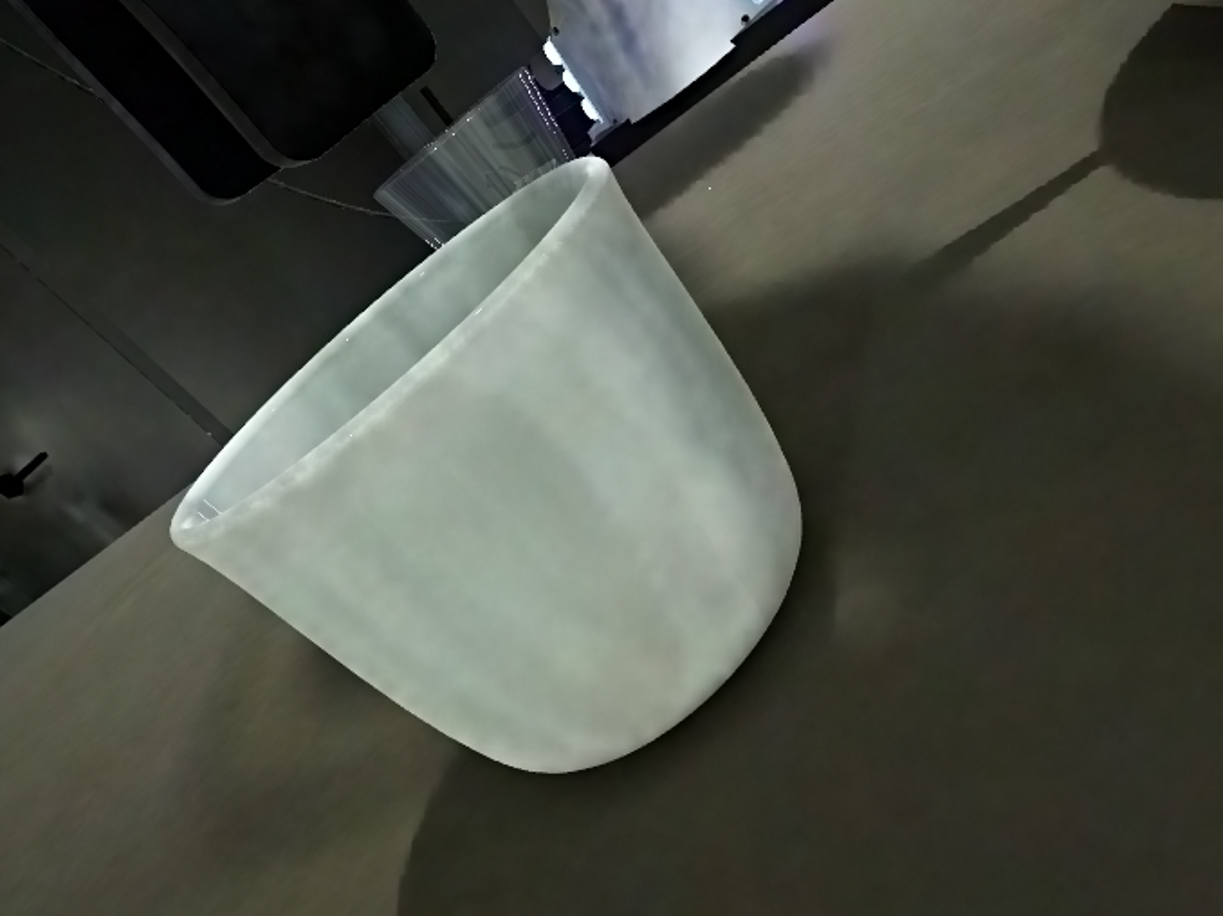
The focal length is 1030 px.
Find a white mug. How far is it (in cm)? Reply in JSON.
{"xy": [643, 540], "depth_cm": 14.7}
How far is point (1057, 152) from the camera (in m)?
0.244
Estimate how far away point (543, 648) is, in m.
0.148
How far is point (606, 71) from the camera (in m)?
0.765
